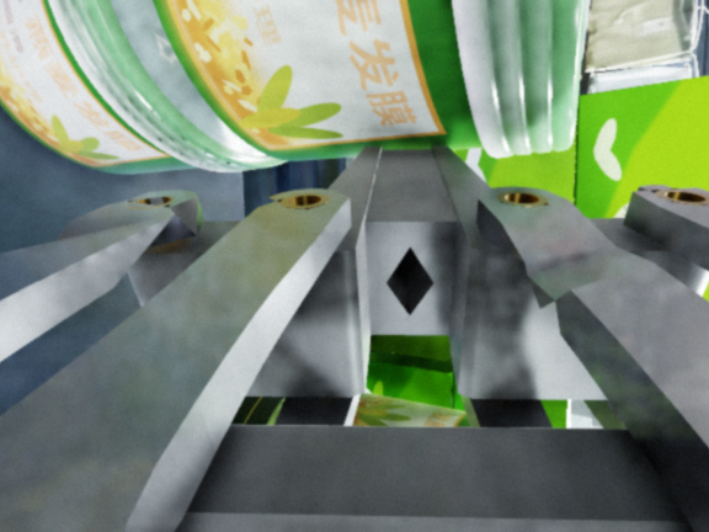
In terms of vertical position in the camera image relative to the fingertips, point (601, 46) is further up.
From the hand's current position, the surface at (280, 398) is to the left.
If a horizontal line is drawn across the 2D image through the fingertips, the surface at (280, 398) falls below it.
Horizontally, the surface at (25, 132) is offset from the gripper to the left.
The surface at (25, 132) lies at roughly 0.151m from the camera.
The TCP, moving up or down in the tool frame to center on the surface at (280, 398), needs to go 0.119m down.
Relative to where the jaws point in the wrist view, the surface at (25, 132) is 0.007m up.
